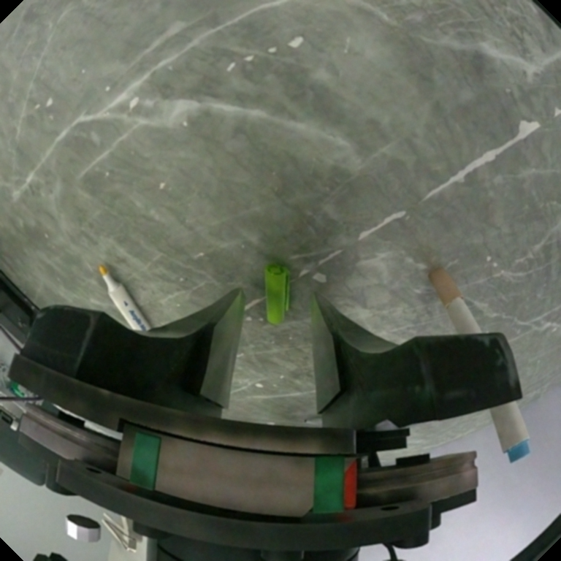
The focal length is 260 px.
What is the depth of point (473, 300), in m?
0.165
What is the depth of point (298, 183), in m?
0.124
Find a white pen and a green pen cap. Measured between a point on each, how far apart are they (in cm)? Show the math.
White pen: at (115, 290), depth ≈ 16.2 cm
Green pen cap: at (277, 277), depth ≈ 14.5 cm
Difference across the image ≈ 11.7 cm
Depth difference = 16.2 − 14.5 = 1.7 cm
Total distance = √(difference across the image² + depth difference²) = √(11.7² + 1.7²) = 11.8 cm
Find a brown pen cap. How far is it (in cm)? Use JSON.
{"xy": [440, 277], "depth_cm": 14.2}
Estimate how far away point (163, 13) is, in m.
0.067
